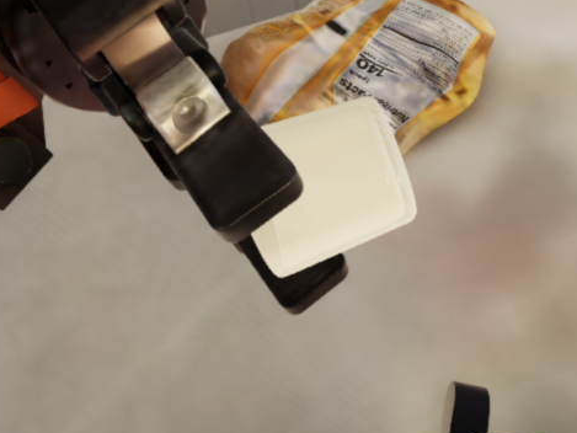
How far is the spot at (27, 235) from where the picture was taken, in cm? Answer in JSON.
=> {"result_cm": 35.9}
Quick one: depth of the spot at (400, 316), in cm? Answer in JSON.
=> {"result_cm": 31.0}
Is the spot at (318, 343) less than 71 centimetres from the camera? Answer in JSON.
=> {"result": true}
